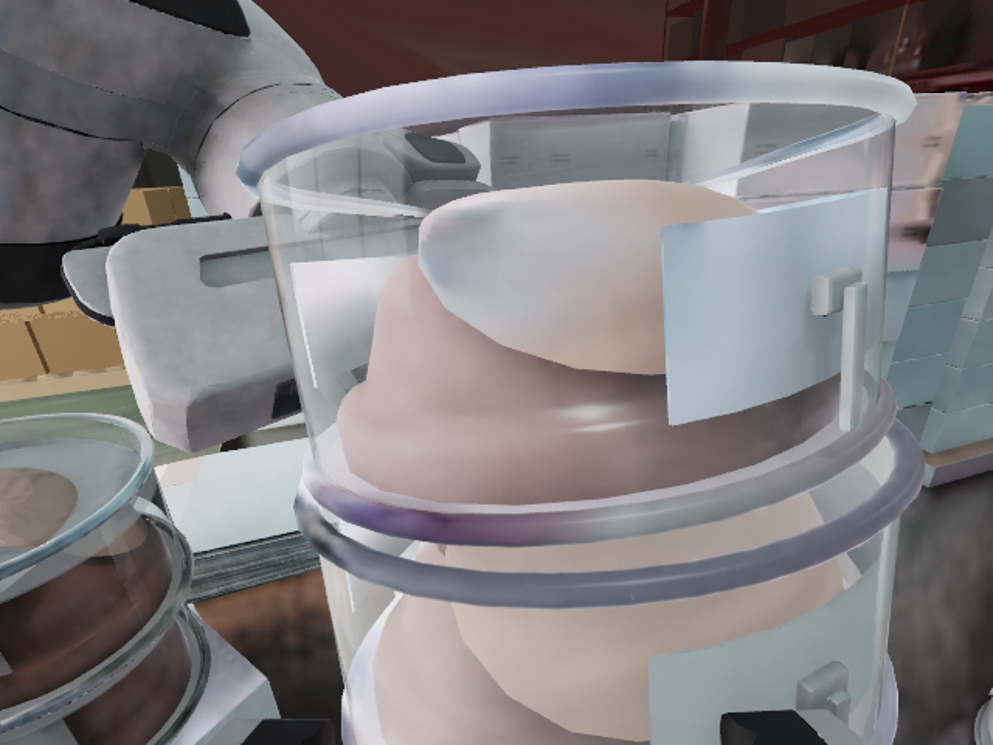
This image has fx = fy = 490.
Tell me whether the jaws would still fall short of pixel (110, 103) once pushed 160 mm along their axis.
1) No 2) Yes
1
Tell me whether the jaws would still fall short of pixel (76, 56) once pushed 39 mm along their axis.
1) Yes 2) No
1
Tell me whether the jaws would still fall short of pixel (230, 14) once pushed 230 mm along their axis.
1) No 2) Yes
1
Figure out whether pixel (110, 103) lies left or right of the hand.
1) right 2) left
2
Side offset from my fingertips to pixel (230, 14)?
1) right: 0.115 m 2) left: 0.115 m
2
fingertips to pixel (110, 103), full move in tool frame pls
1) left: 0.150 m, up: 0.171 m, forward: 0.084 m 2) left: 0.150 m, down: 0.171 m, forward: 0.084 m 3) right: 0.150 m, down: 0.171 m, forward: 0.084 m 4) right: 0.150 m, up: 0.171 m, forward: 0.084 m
1
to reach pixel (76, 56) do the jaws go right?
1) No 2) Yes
1
